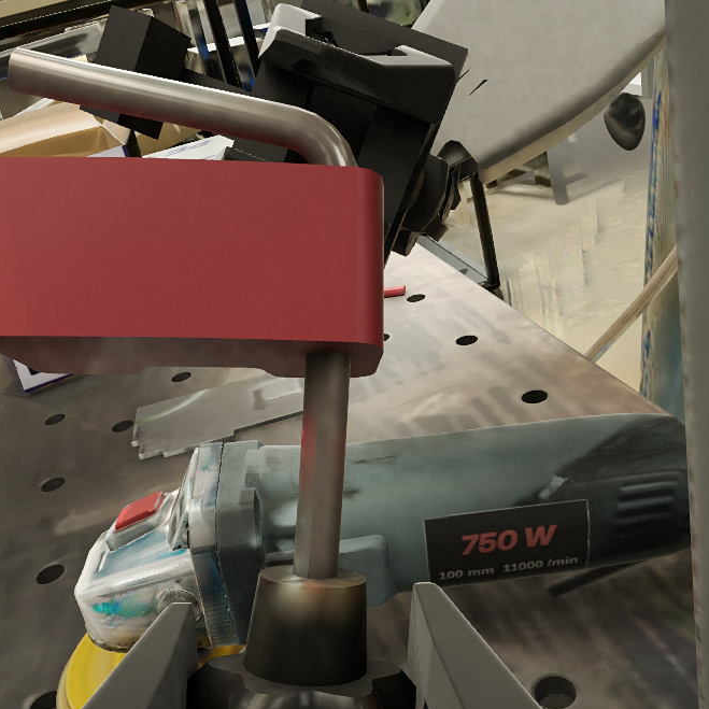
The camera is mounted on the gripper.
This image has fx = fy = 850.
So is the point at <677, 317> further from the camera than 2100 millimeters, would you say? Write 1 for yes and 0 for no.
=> 0
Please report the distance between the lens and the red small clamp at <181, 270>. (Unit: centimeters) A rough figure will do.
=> The depth of the red small clamp at <181, 270> is 10 centimeters.
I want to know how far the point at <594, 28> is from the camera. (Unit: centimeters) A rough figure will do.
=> From the lens, the point at <594, 28> is about 38 centimeters away.
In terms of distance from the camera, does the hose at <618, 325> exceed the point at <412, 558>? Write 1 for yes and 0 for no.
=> 1
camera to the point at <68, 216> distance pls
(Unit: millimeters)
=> Seen from the camera, the point at <68, 216> lies at a depth of 98 millimeters.
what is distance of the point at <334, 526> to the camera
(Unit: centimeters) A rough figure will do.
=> The depth of the point at <334, 526> is 10 centimeters.
